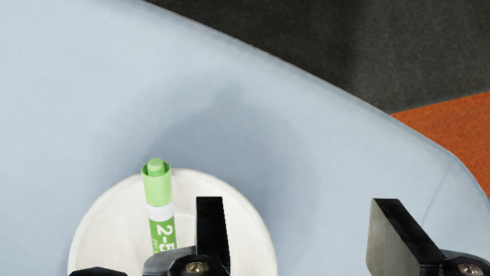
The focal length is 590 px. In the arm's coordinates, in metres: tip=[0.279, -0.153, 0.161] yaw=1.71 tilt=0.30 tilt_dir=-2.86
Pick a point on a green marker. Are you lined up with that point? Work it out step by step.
Green marker: pixel (158, 231)
Where the gripper would land: (246, 167)
Offset right in the image: about -0.058 m
Offset up in the image: about -0.036 m
Image right, in the arm's axes = (cos(yaw), sin(yaw)) = (cos(1.71), sin(1.71)) = (-0.139, 0.990)
Image up, in the arm's axes = (-sin(yaw), cos(yaw)) = (-0.990, -0.139)
Move = offset right * image right + offset up * image up = -0.058 * (-0.139, 0.990) + (-0.036) * (-0.990, -0.139) = (0.044, -0.052) m
New position = tip + move = (0.279, -0.153) + (0.044, -0.052) = (0.323, -0.205) m
Length of the move = sqrt(0.044^2 + (-0.052)^2) = 0.068 m
Lined up (within 0.02 m)? 0.068 >= 0.02, so no
